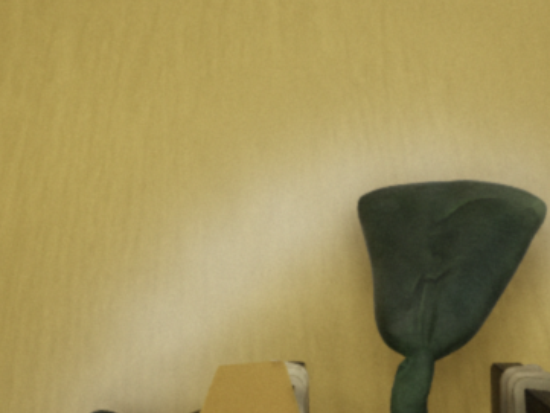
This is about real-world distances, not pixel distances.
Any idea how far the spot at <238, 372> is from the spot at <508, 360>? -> 13.0 centimetres
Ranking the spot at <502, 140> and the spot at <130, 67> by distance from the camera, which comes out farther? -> the spot at <130, 67>
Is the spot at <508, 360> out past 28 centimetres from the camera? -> no
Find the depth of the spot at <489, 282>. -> 11.8 centimetres
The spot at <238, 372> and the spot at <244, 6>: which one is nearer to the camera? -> the spot at <238, 372>
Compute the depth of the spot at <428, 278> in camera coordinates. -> 12.2 centimetres
